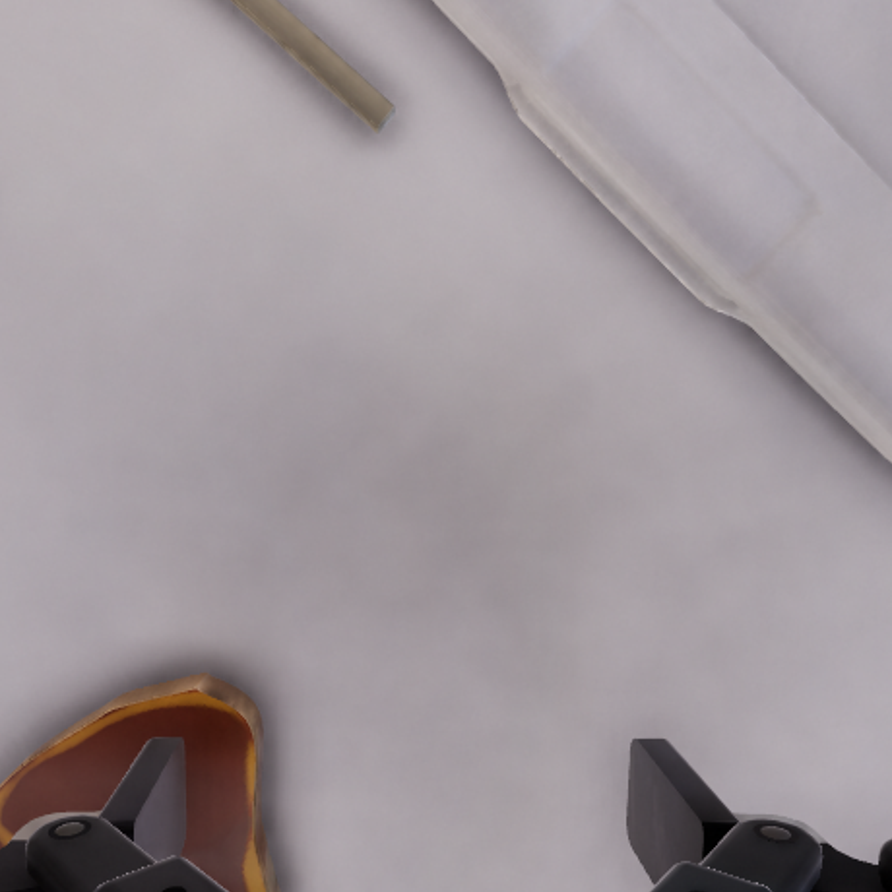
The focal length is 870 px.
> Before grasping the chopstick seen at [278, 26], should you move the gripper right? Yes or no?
No
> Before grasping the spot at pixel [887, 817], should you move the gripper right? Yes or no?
Yes
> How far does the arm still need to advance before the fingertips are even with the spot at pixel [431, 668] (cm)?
1.4 centimeters
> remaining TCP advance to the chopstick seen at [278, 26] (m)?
0.008 meters
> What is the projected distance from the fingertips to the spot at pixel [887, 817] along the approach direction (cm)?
1.2 centimeters
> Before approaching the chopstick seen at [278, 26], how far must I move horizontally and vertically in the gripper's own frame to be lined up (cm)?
Left 2.5 centimeters, up 14.5 centimeters
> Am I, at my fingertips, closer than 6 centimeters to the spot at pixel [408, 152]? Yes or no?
No
